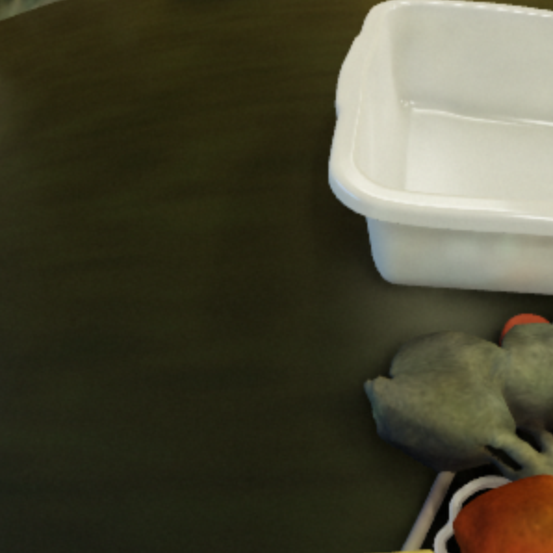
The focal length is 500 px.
depth from camera for the surface at (x=273, y=535)
Report lengths in centimeters. No need to be exact. 24 centimeters.
depth from camera for the surface at (x=97, y=442)
Report lengths in centimeters. No need to be exact. 29 centimeters.
depth from camera for the surface at (x=167, y=19)
Report lengths in centimeters. No need to be exact. 70 centimeters.
depth from camera for the surface at (x=487, y=386)
Report lengths in centimeters. No need to be exact. 24 centimeters.
depth from camera for the surface at (x=409, y=492)
Report lengths in centimeters. No need to be exact. 24 centimeters.
